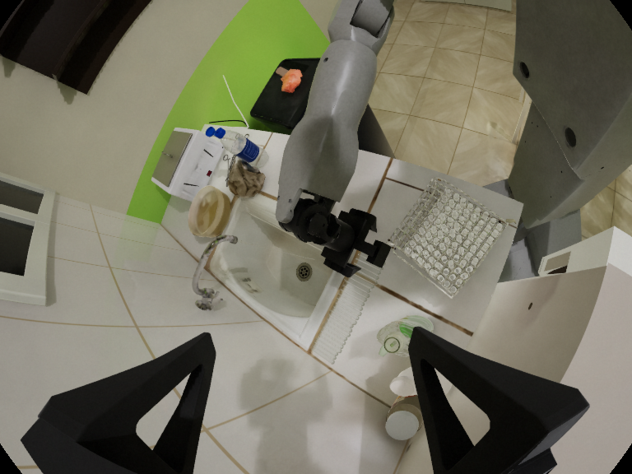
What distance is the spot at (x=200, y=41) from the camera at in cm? 89.8
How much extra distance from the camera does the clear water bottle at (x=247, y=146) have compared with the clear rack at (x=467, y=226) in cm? 29.2
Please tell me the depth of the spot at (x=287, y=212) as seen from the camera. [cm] 38.4
